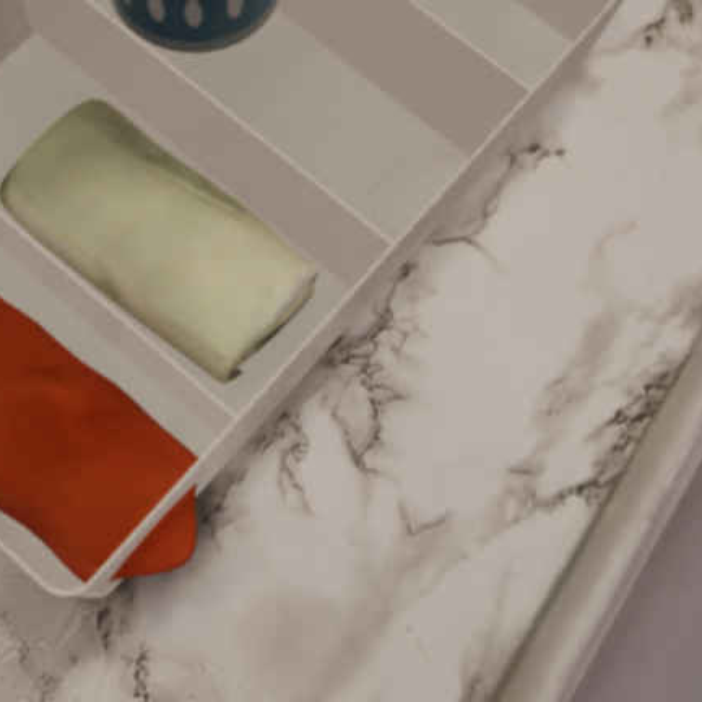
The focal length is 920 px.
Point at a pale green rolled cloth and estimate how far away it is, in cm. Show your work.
Position in the image: (220, 307)
Edge pixels: (36, 139), (277, 332)
Size in pixels = √((277 − 36)² + (332 − 139)²) = 309 px
Real size ≈ 10.4 cm
Distance = focal length × real size ÷ size in pixels = 920 × 10.4 ÷ 309 = 31.0 cm
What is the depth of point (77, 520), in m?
0.273
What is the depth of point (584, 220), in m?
0.349
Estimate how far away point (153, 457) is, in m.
0.280
